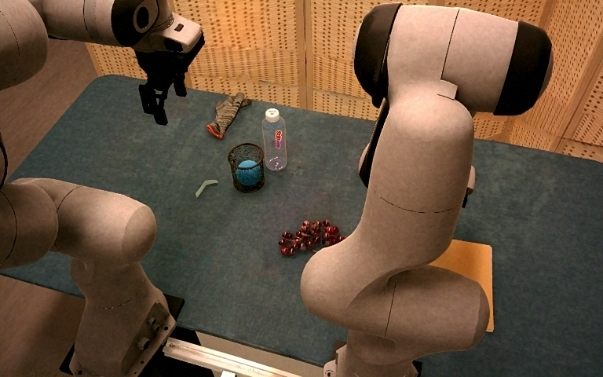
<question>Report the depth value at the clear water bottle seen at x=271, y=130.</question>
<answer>That's 1210mm.</answer>
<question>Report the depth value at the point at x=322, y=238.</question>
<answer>That's 1154mm.</answer>
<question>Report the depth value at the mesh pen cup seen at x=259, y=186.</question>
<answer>That's 1275mm.</answer>
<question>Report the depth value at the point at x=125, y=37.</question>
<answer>That's 768mm.</answer>
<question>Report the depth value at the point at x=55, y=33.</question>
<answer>That's 784mm.</answer>
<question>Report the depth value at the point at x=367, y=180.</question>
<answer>That's 948mm.</answer>
